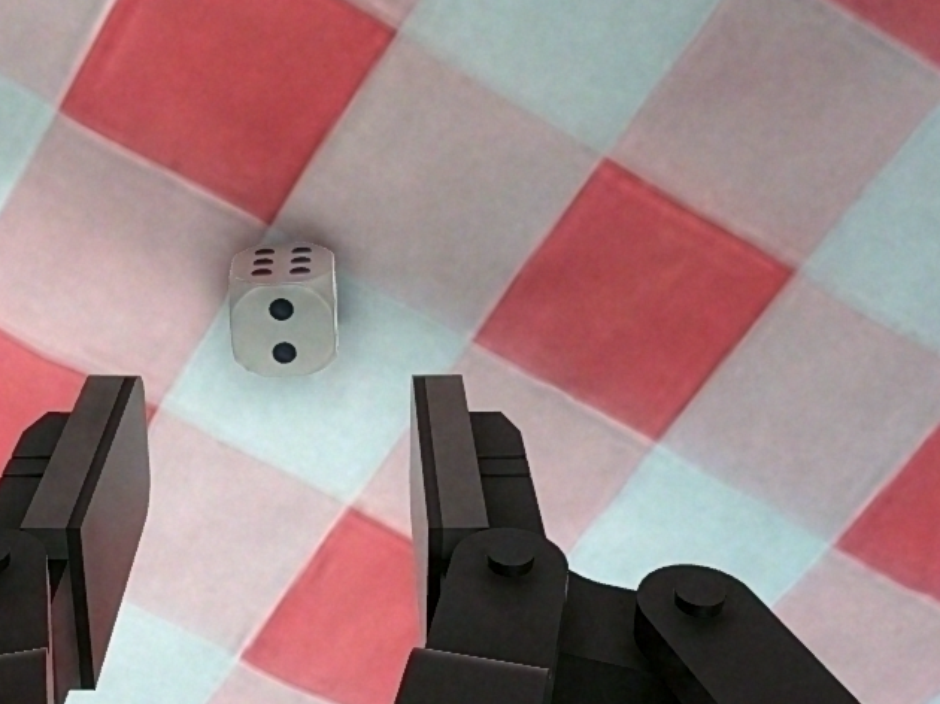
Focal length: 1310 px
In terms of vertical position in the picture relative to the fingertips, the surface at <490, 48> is further up.
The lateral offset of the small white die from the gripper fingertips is 5 mm left.
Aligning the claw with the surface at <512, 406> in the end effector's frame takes 38 mm right and 24 mm down.
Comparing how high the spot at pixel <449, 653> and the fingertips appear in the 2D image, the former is lower.
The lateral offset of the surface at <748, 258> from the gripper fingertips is 78 mm right.
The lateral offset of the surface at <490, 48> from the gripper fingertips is 32 mm right.
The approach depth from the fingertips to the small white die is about 38 mm.
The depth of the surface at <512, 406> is 235 mm.
